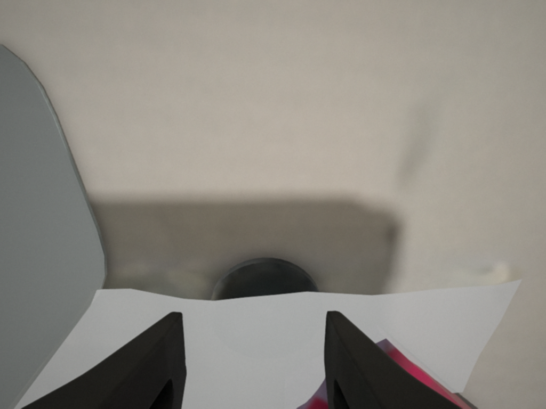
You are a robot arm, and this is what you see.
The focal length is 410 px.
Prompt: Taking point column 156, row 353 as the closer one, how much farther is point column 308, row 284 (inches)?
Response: Approx. 0.9 inches

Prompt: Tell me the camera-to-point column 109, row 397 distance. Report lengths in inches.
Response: Approx. 2.1 inches

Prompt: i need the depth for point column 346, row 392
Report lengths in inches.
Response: Approx. 2.7 inches

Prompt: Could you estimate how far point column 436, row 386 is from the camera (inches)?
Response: Approx. 3.9 inches

